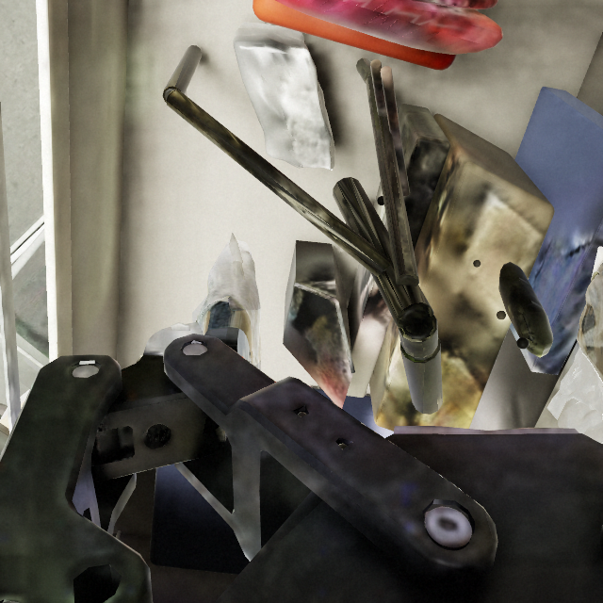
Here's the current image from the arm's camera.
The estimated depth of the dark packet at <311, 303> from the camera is 46 centimeters.
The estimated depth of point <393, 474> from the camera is 8 centimeters.
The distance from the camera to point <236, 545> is 62 centimeters.
